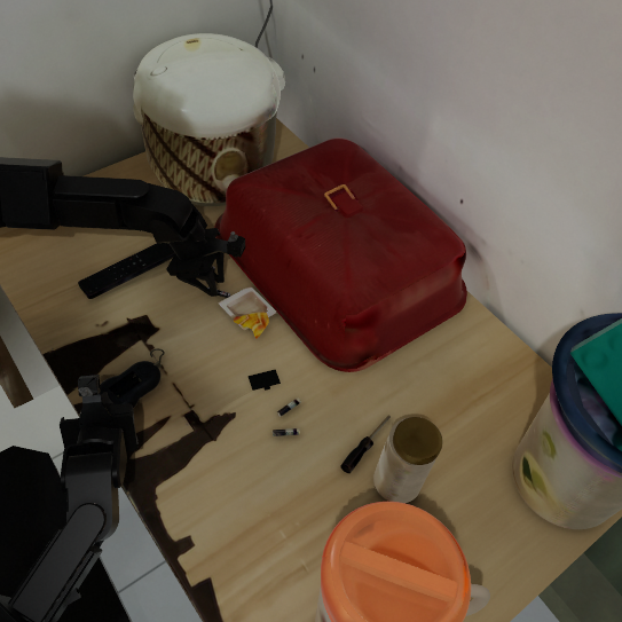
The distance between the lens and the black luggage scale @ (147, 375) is 43.0 inches.
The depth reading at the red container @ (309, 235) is 45.3 inches.
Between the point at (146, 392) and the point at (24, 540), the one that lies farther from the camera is the point at (24, 540).
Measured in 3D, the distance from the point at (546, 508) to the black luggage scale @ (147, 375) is 25.5 inches.
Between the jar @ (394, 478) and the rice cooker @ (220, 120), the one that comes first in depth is the jar.
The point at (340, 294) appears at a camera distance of 42.8 inches.
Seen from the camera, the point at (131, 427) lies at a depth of 38.0 inches.
